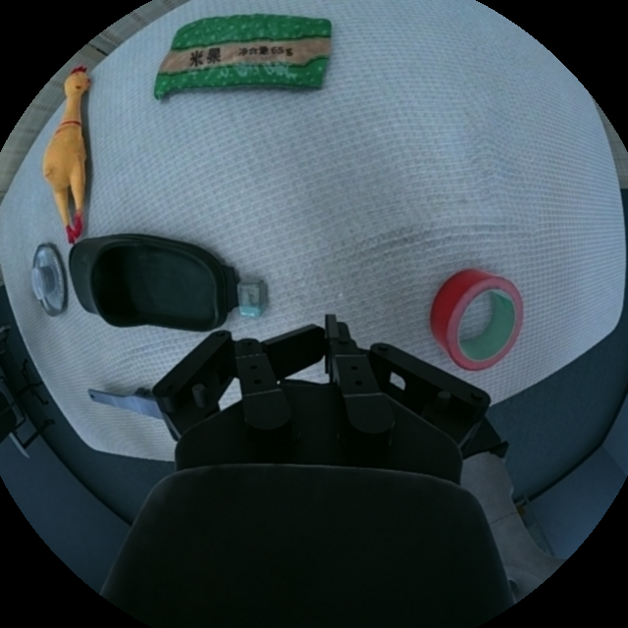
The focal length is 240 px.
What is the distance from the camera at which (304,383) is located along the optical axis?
8.6cm

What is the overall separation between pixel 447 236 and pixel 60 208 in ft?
1.73

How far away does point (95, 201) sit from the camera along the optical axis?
218mm

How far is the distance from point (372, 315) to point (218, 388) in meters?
0.19

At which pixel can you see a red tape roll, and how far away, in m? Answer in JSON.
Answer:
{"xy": [468, 282], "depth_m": 0.203}

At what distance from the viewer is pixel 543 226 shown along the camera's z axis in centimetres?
20.3

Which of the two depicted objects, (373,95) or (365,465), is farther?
(373,95)

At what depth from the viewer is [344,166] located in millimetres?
206

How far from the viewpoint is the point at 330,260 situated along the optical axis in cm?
23.9

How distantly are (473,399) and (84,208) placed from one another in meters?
0.46

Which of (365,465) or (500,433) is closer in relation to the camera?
(365,465)

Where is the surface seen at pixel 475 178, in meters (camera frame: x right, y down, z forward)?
(0.177, -0.149, 0.197)

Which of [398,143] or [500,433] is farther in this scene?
[500,433]

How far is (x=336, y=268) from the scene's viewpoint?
0.24 meters

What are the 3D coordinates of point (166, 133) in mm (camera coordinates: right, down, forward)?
(-173, -212, 193)

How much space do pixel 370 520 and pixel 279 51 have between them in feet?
1.02

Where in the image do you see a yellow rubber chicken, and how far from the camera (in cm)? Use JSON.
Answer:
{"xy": [75, 178], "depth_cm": 17.6}

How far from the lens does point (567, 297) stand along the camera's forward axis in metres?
0.23

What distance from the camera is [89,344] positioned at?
296mm
